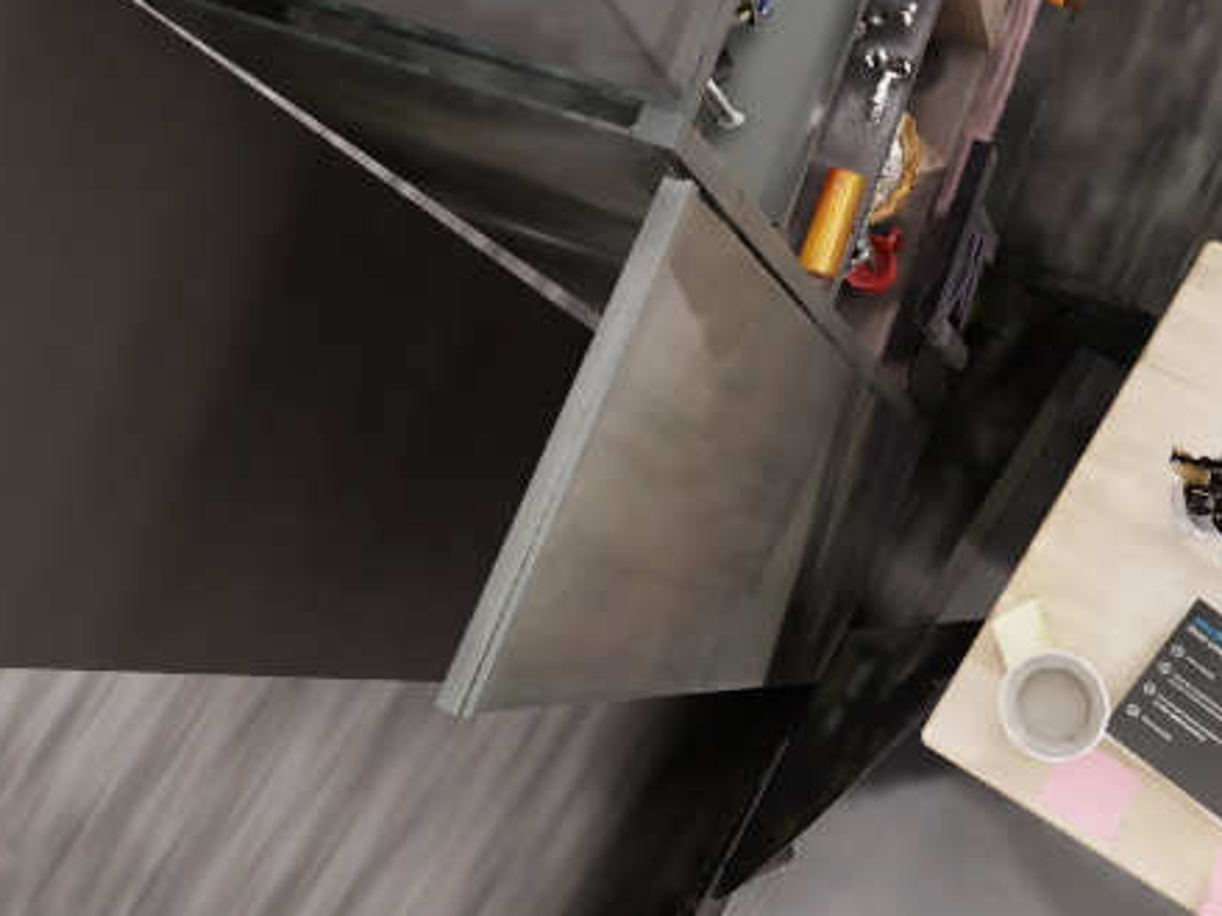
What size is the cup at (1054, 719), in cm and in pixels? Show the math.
True size ≈ 10.5 cm
Edges: (1054, 649), (1054, 762)
Apparent size = 762 - 649 = 113 px
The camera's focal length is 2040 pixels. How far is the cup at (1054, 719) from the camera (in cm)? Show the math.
Depth = focal length × true size / apparent size = 2040 × 10.5 / 113 = 189.6 cm
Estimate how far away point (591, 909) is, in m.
3.115
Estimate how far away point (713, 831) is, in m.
3.086
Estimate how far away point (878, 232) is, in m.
2.445
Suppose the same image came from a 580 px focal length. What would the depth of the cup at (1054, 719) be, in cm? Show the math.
Depth = focal length × true size / apparent size = 580 × 10.5 / 113 = 53.9 cm
